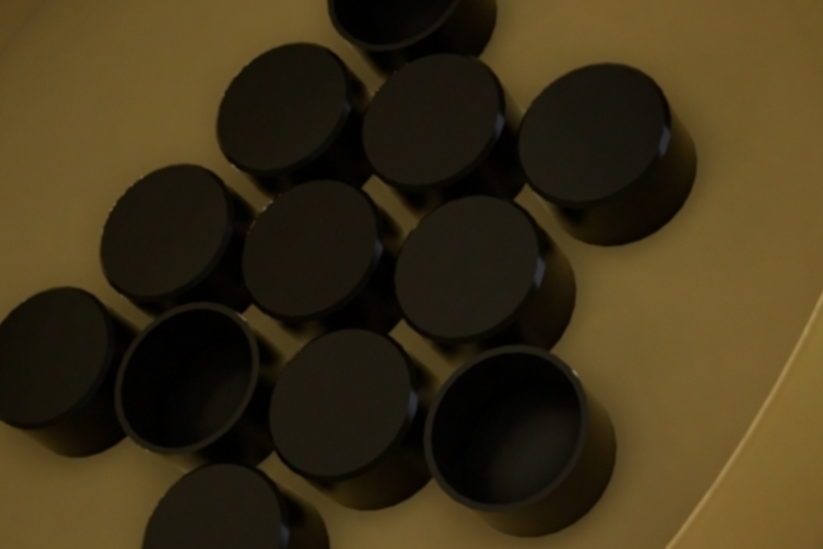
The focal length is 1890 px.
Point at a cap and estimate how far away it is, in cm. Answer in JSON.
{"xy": [468, 303], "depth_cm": 39.9}
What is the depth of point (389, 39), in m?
0.458
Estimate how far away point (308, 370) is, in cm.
40.6
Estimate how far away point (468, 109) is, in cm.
41.9
